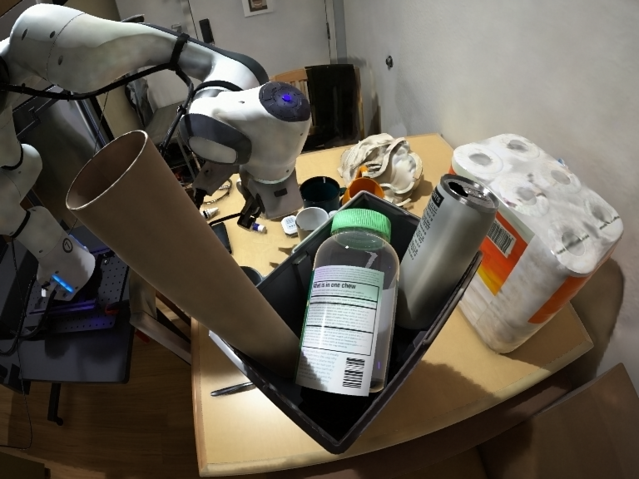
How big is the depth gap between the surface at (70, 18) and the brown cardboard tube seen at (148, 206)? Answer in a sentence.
The surface at (70, 18) sits 12.2 centimeters further back.
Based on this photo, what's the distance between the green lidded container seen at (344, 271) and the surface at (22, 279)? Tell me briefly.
Best guess: 112.9 centimeters.
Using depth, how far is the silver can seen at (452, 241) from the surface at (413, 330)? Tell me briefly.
Estimated: 25.4 centimeters.
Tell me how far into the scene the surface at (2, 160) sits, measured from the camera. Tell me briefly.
Looks like 35.9 centimeters.
